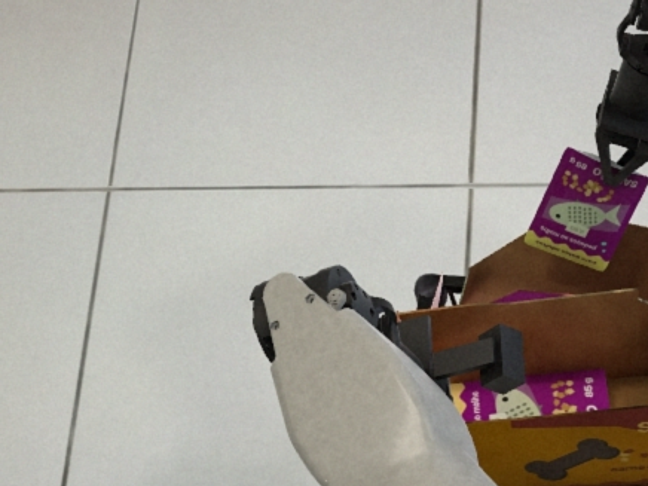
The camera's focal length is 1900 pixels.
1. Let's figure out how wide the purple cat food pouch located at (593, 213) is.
0.10 m
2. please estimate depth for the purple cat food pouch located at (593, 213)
2.03 m
